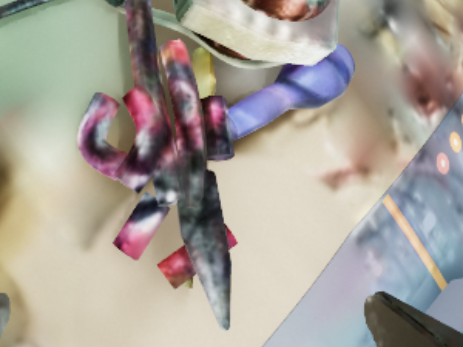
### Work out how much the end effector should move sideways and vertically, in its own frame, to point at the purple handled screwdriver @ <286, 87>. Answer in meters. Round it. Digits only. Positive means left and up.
-0.05, 0.04

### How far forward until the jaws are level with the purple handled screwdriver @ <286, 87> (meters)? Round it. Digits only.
0.12

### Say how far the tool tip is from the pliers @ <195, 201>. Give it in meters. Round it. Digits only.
0.07

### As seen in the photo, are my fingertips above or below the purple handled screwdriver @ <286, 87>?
below

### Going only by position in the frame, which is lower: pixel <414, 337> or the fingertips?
pixel <414, 337>

